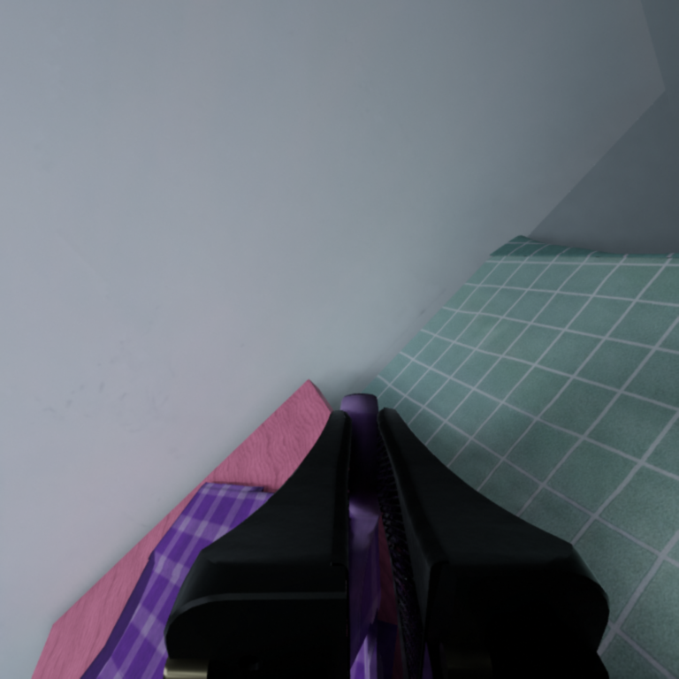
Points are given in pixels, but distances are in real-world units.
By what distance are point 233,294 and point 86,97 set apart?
232 mm

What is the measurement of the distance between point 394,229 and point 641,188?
506 mm

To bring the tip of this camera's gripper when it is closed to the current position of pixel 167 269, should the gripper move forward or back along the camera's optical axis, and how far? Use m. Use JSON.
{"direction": "forward", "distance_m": 0.295}

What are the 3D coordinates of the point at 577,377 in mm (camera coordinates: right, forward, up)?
(211, 330, -34)

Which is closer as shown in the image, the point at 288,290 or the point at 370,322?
the point at 288,290

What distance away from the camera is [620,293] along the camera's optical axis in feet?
1.193

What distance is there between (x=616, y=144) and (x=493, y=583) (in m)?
0.808

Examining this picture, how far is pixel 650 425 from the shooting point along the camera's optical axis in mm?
267

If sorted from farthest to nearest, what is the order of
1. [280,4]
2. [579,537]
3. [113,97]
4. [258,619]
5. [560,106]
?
[560,106], [280,4], [113,97], [579,537], [258,619]

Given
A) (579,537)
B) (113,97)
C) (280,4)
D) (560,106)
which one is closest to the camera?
(579,537)

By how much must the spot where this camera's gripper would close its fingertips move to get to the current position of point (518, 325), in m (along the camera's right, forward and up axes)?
(0.195, 0.301, 0.046)

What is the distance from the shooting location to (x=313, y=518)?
0.213 feet

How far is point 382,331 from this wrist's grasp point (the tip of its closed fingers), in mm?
419

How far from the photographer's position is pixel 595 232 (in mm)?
648

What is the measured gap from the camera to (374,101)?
18.15 inches

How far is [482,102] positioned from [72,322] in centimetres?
58.4

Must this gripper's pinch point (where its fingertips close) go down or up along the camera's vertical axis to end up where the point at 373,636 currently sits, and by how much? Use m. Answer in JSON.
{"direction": "down", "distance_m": 0.070}

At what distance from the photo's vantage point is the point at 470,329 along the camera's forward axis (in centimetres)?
47.4

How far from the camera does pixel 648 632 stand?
19.9 cm

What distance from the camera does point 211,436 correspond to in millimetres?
476

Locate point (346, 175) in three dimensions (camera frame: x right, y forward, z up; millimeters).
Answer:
(8, 468, 206)

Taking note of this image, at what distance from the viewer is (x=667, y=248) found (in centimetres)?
72.9

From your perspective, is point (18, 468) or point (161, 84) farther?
point (18, 468)

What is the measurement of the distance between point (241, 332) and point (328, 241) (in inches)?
6.26

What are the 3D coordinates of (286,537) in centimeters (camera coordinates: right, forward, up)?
(-0.8, 5.9, -3.1)

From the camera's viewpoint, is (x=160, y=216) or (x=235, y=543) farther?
(x=160, y=216)

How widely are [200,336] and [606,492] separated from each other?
0.411 metres
